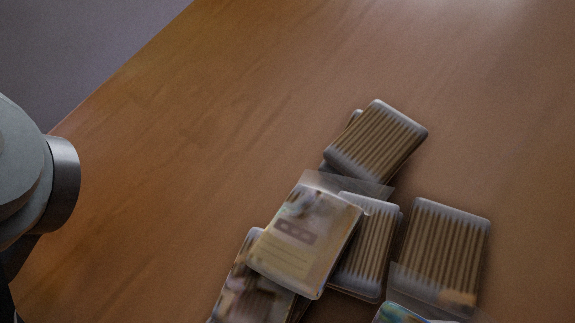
Query: What's the length of the vector from the packet at x=365, y=147 to the spot at x=112, y=104?
Result: Roughly 0.265 m.
Query: What's the length of the vector from the spot at x=320, y=112 to the spot at x=283, y=199?
Result: Roughly 0.093 m.
Query: What's the length of the vector from the spot at x=242, y=182 to the spot at x=321, y=38?
Result: Roughly 0.179 m.
Query: What's the length of the vector from the spot at x=179, y=16 to the spot at x=329, y=121?
Result: Roughly 0.231 m.
Query: Estimate depth: the packet at x=365, y=147.
Result: It's about 0.282 m away.
Query: What depth does the camera see the spot at x=329, y=121 at?
Result: The depth is 0.335 m.
Query: At what distance from the camera does the spot at x=179, y=16 appear?
Result: Looks like 0.425 m.
Query: How far does the spot at x=283, y=199 lie from the point of view of this shot?
Result: 0.305 m, roughly.
